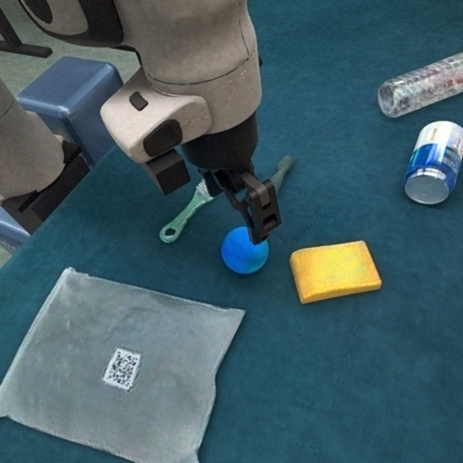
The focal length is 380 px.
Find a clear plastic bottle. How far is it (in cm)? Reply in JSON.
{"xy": [448, 76], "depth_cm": 62.8}
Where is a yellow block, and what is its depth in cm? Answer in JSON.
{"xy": [346, 272], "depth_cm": 49.0}
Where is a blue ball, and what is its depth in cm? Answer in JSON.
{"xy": [234, 255], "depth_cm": 49.5}
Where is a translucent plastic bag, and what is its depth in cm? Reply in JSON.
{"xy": [119, 357], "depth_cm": 46.9}
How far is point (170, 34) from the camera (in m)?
0.238
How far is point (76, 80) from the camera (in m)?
0.871
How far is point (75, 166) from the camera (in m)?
0.739
